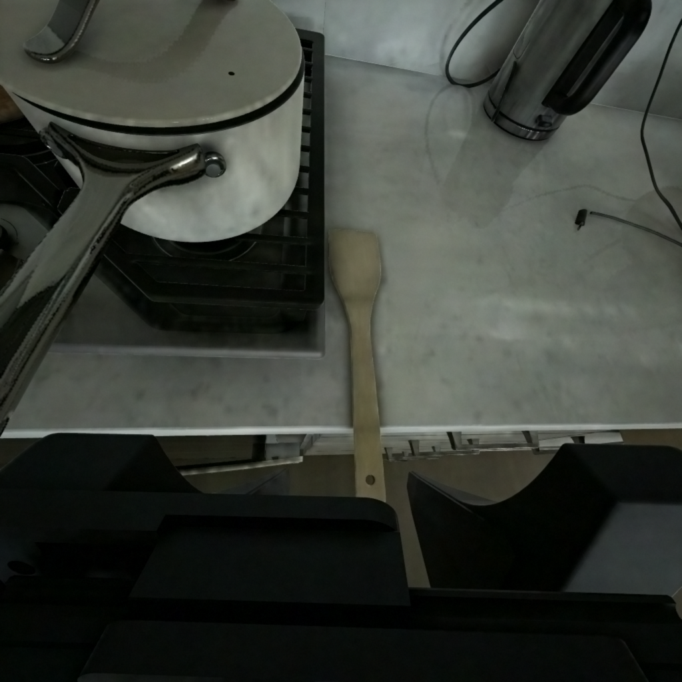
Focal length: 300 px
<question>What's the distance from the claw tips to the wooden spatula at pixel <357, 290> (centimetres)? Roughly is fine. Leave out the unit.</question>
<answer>22</answer>
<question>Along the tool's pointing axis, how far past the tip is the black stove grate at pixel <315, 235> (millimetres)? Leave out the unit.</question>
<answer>212</answer>
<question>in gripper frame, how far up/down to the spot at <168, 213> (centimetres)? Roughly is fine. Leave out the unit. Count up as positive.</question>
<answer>11</answer>
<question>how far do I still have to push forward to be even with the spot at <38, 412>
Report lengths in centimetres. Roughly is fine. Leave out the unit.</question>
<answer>8</answer>
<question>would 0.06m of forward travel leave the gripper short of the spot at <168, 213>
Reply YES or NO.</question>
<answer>YES</answer>
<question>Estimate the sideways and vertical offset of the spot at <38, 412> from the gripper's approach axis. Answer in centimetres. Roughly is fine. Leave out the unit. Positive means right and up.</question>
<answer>[-25, -3]</answer>
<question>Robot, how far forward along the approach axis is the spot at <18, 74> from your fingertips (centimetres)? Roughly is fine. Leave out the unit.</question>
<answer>10</answer>
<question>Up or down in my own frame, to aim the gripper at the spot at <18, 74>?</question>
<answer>up</answer>
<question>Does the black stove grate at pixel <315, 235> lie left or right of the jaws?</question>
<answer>left</answer>
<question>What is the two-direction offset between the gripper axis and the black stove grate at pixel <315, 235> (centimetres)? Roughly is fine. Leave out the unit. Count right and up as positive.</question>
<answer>[-3, 9]</answer>
